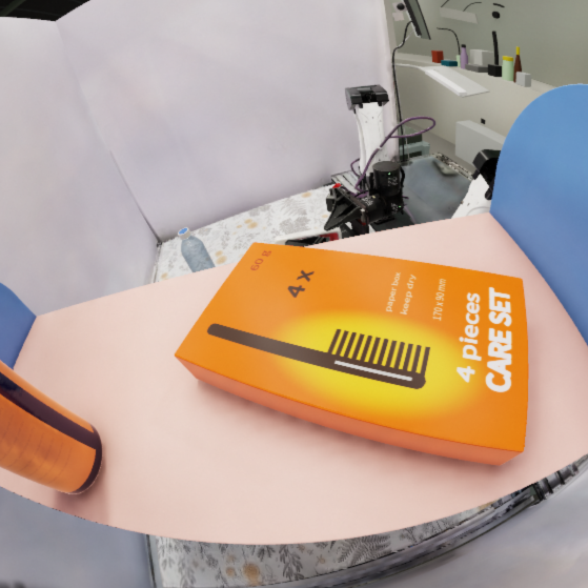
[request] How much further from the camera does the translucent bottle @ x=199, y=250 appear to be than the surface at x=68, y=445?
[reply] The translucent bottle @ x=199, y=250 is more remote from the camera than the surface at x=68, y=445 by 61.3 centimeters.
[request] What's the distance to the orange box @ x=363, y=319 from the camera position?
[reply] Along the camera's viewing axis, the orange box @ x=363, y=319 is 14.6 centimeters out.
[request] how far is it the translucent bottle @ x=199, y=250 to the orange box @ x=363, y=319
[reply] The orange box @ x=363, y=319 lies at a distance from the translucent bottle @ x=199, y=250 of about 66.1 centimeters.
